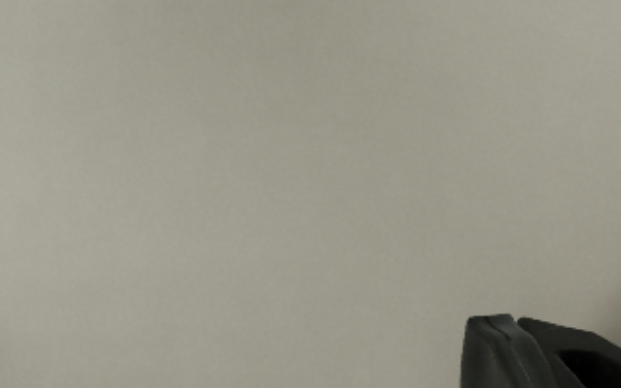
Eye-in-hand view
i need the depth for point (x=434, y=188)
Report lengths in mm. Leave out the unit.
189
what is distance of point (x=307, y=65) to the camera
Report lengths in mm. Leave out the unit.
185
point (x=321, y=24) further than 150mm from cam
yes
